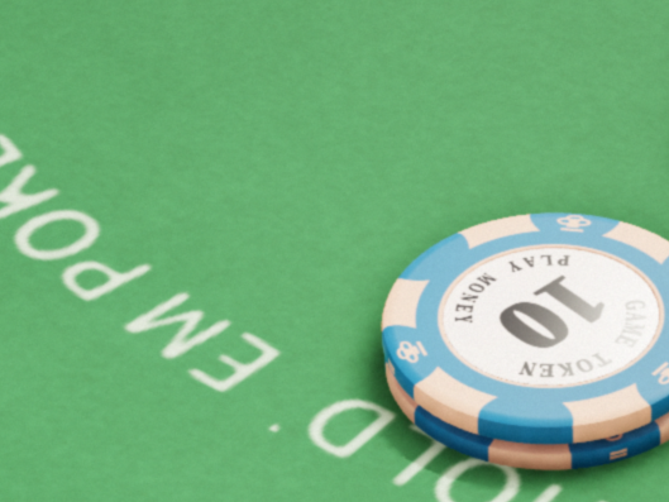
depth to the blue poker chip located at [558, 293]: 0.528 m
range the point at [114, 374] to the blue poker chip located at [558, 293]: 0.053 m
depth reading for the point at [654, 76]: 0.572 m
